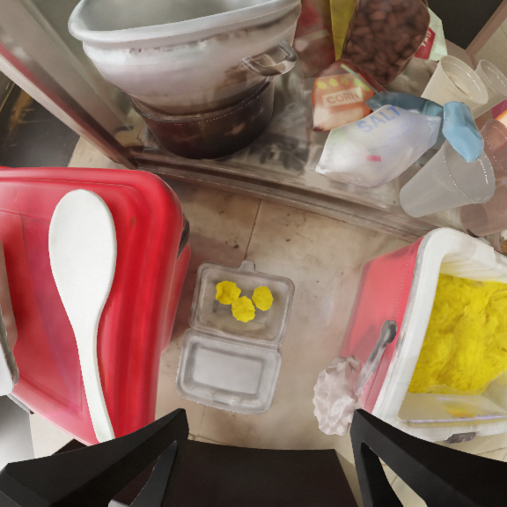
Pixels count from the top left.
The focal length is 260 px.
the white plastic spoon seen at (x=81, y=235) forward offset from the fingertips along the tool axis: 0.068 meters.
Cam view up-or-down from the gripper axis for the translucent plastic cup seen at (x=420, y=194): Up.
the translucent plastic cup seen at (x=420, y=194) left-right relation to gripper: Right.
forward gap from fingertips along the tool axis to the translucent plastic cup seen at (x=420, y=194): 0.247 meters.
range to the red cooler box seen at (x=388, y=281) from gripper tips: 0.282 meters.
end effector to pixel (x=110, y=297) axial: 0.063 meters.
pixel (x=277, y=457) forward separation from the jaw tips along the tool axis: 0.246 meters.
sideways alignment to pixel (x=277, y=457): Right 0.022 meters.
